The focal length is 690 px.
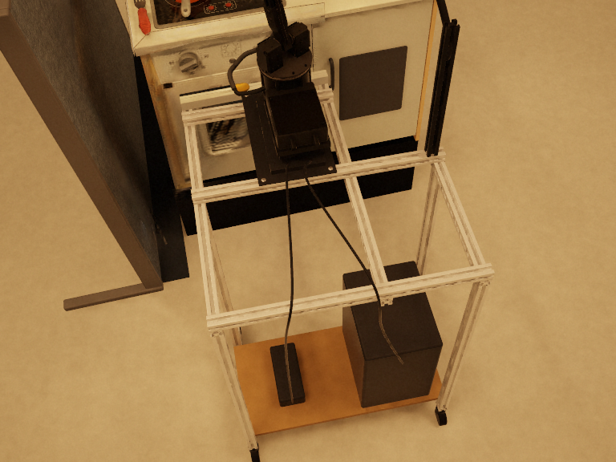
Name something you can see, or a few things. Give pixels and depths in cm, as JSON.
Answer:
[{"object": "kitchen utensil", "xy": [143, 24], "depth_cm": 142.2}]

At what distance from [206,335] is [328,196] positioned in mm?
520

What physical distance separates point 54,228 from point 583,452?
1.510 meters

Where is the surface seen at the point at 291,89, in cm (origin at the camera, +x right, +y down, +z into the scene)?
(-2.9, -25.3, 123.7)

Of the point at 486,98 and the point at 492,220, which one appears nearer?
the point at 492,220

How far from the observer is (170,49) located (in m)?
1.435

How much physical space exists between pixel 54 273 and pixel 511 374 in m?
1.237

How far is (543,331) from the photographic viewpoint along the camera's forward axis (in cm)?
175.4

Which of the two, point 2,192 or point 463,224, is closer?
point 463,224

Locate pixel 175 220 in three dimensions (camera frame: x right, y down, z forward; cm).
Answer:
(-38.2, -2.9, 199.3)

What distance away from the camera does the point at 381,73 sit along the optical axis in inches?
63.88

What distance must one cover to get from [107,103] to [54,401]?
75.3 cm

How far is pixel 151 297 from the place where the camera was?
6.083 ft

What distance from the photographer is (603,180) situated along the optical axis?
2024 mm

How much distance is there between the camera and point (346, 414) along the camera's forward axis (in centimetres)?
156.9

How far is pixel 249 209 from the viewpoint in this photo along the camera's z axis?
76.10 inches

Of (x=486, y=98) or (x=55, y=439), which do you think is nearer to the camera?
(x=55, y=439)

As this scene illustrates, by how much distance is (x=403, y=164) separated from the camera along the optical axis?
1260 millimetres
